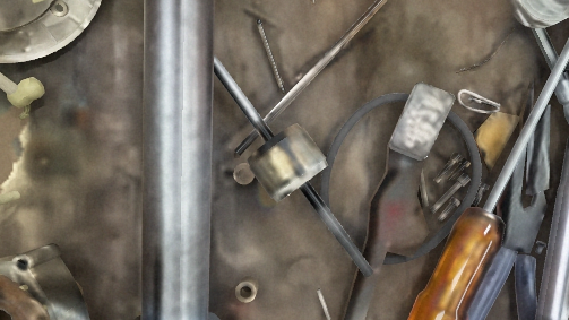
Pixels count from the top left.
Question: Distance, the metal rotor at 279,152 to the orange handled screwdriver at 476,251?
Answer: 121 mm

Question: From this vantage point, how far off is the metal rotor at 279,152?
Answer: 258 mm

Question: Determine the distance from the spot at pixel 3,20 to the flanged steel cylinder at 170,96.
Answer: 113 mm

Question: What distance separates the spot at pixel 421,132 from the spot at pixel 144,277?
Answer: 166 mm

